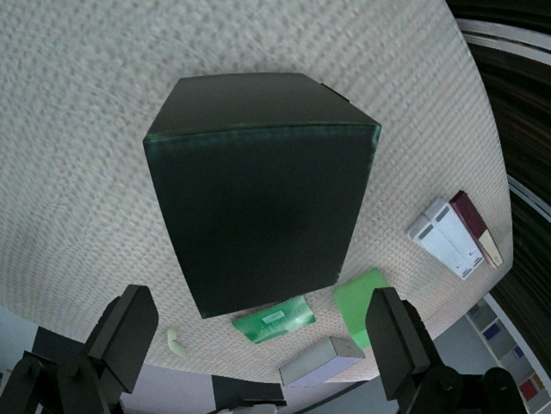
Say how far the black box at pixel 237,238 is from the shallow rectangular box at pixel 332,363. (in cm) Round it. 39
Of the green packet at pixel 263,320 and the spot at 318,90, which lies nearer to the camera? spot at 318,90
What distance is the black box at pixel 237,238 from the camera at? (in cm) Round it. 11
Judge whether the long white slab at pixel 427,229 lies more than 50 cm away from the camera. No.
Which is further off, the spot at 282,237 or the shallow rectangular box at pixel 332,363? shallow rectangular box at pixel 332,363
